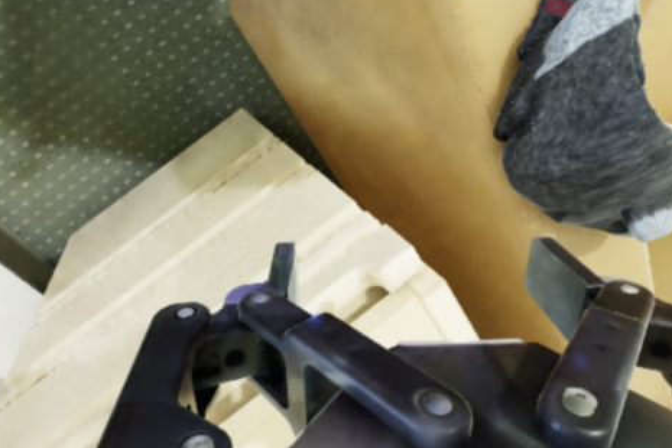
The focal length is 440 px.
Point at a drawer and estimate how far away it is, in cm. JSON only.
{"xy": [152, 276], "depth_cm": 45.5}
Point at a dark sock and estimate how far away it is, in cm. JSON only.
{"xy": [575, 159], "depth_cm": 24.2}
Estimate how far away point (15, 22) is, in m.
0.704
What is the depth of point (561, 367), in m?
0.084
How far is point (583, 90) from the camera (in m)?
0.230
